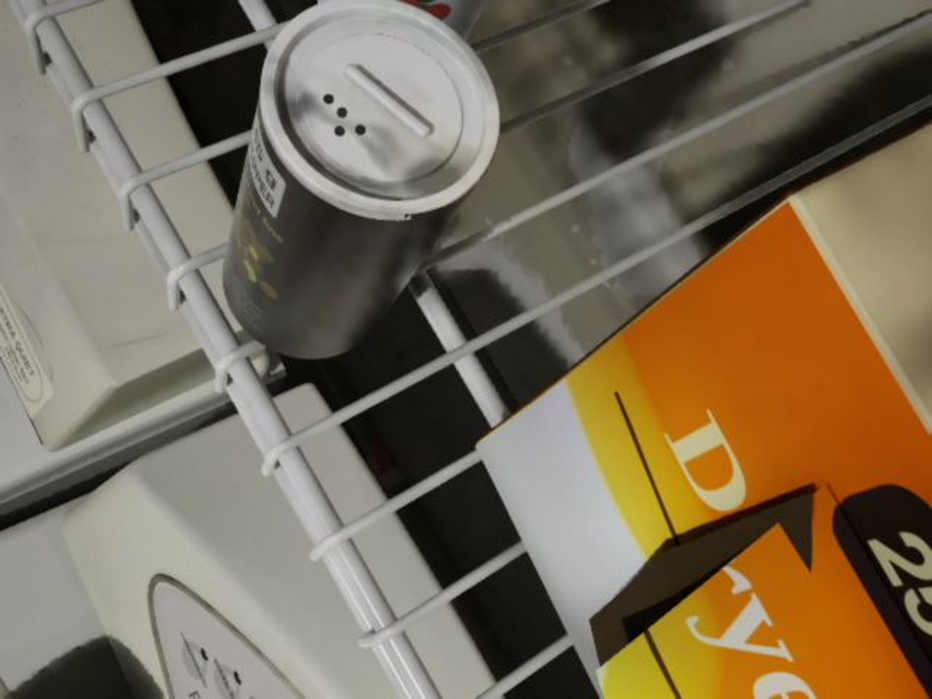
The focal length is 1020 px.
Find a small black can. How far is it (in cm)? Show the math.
Position in the image: (316, 249)
Endpoints: (246, 158), (464, 203)
Apparent size = √((464 − 246)² + (203 − 158)²) = 223 px
True size ≈ 4.1 cm
Depth = focal length × true size / apparent size = 1020 × 4.1 / 223 = 18.8 cm
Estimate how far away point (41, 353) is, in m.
0.498
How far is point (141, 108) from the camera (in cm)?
50.8
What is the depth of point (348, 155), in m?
0.168
